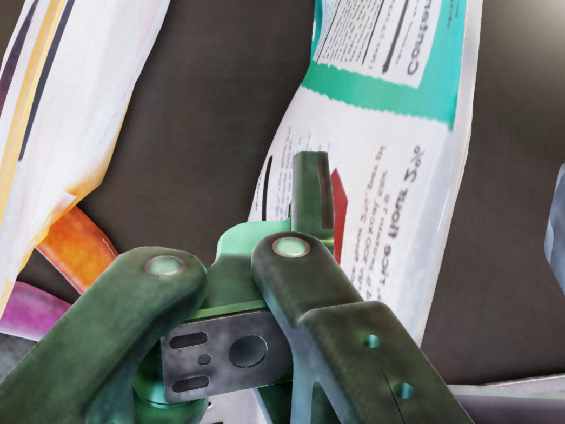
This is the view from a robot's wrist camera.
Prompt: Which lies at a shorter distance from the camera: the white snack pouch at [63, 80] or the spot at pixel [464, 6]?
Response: the spot at pixel [464, 6]

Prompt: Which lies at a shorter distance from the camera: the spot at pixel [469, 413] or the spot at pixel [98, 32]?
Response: the spot at pixel [469, 413]

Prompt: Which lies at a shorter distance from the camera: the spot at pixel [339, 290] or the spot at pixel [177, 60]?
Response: the spot at pixel [339, 290]

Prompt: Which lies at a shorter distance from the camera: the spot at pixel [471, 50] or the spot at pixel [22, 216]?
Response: the spot at pixel [471, 50]

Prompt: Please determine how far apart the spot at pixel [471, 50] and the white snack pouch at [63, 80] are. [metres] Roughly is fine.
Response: 0.10 meters

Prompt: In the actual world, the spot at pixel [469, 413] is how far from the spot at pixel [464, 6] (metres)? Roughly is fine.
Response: 0.09 meters

